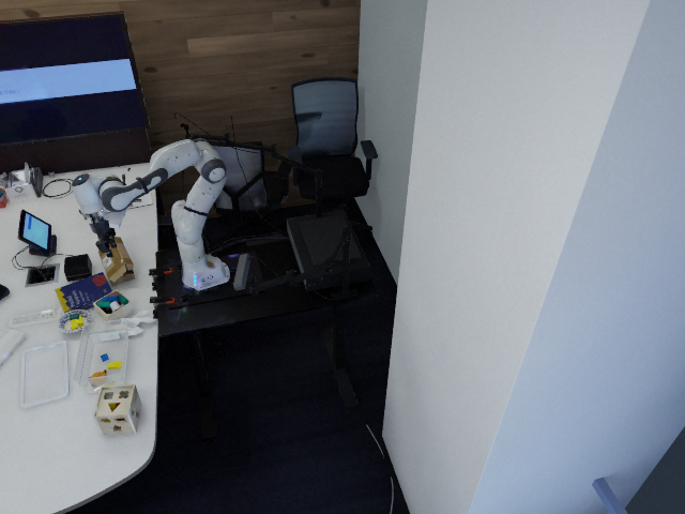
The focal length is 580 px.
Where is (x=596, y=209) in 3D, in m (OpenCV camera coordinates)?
(0.510, -0.095, 1.177)

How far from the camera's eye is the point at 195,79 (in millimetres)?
3941

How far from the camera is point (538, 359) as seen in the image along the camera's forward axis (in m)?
1.490

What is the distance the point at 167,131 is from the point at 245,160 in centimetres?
75.1

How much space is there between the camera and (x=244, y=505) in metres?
2.909

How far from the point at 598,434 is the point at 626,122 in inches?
47.31

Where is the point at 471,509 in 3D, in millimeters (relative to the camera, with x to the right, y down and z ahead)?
(442, 865, 2008)

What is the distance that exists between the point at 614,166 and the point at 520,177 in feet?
0.833

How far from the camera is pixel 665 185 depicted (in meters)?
1.186

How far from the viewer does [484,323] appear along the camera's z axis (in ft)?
5.431

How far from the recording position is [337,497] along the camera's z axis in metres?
2.953

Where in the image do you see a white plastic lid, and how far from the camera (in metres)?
(41, 363), 2.612 metres

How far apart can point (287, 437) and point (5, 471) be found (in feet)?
4.599

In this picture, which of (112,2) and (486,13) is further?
(112,2)

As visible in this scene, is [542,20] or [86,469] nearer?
[542,20]

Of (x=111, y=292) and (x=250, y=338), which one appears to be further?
(x=250, y=338)

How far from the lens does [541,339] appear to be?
143.4cm

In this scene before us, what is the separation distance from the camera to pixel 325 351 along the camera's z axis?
366.8cm

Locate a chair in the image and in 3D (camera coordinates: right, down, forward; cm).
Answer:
(347,185), at (3.3, -49.0, 402.8)

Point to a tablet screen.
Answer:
[36, 227]

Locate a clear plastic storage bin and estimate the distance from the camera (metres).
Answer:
(120, 345), 2.704 metres
